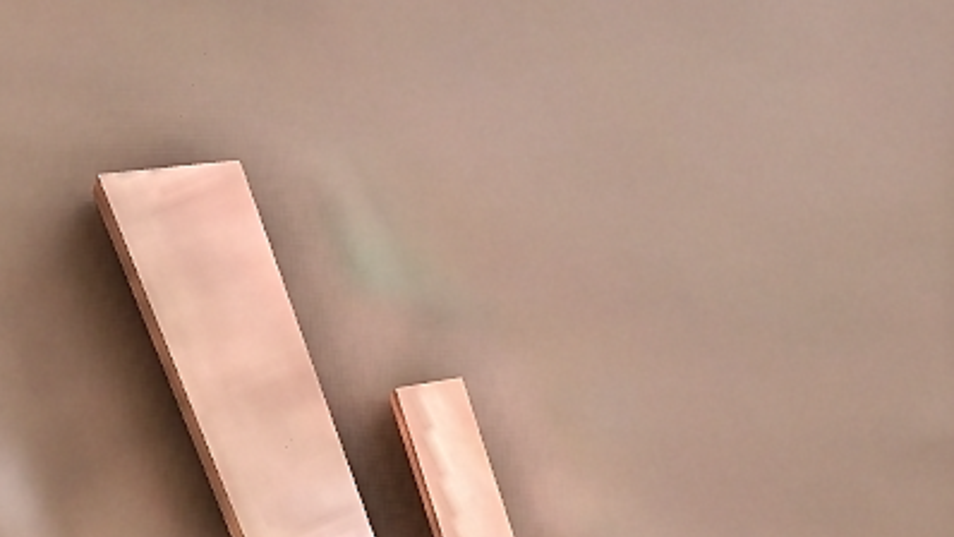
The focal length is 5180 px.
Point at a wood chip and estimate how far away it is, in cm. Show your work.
Position in the image: (171, 245)
Edges: (175, 393), (306, 346)
Size in pixels = √((306 − 175)² + (393 − 346)²) = 139 px
Real size ≈ 1.4 cm
Distance = focal length × real size / size in pixels = 5180 × 1.4 / 139 = 52.2 cm
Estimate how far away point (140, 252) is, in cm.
50.9
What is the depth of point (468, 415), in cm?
51.1
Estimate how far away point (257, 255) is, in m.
0.51
